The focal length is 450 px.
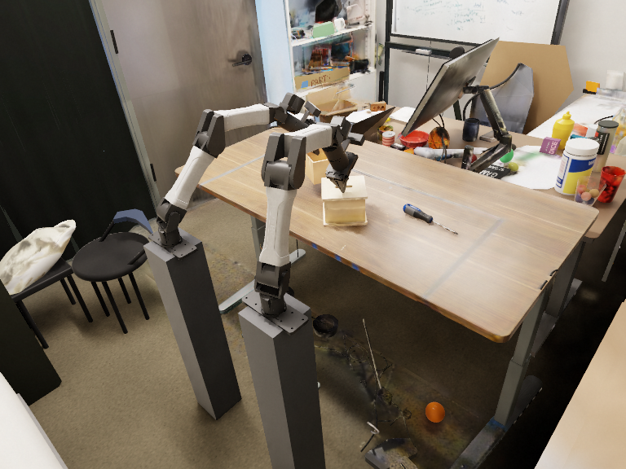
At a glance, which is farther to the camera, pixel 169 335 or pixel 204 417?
pixel 169 335

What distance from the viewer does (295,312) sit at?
1204 mm

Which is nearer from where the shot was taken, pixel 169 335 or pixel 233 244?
pixel 169 335

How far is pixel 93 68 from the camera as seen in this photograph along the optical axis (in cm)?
263.4

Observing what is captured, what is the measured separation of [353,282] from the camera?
2606mm

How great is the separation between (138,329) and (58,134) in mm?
1236

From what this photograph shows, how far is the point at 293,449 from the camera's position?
145.0cm

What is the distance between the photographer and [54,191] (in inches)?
107.18

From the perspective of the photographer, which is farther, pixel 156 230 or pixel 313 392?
pixel 156 230

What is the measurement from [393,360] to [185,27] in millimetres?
2329

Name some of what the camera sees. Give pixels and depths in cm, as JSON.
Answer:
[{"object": "clear cup", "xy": [591, 184], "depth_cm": 177.6}, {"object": "white wipes canister", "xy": [567, 177], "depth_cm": 180.4}, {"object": "red cup", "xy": [614, 174], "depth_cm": 176.2}, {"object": "wooden box", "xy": [352, 215], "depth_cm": 151.5}]

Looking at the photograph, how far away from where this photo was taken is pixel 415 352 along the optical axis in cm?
216.4

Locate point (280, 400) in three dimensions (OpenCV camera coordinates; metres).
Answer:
(-0.093, 0.478, 1.305)

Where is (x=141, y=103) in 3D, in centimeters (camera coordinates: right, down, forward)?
(-109.2, -83.3, 288.3)

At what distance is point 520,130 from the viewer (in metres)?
2.947

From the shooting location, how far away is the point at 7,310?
1.836m

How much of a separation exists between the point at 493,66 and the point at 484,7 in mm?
374

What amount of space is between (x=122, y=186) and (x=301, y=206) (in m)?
1.870
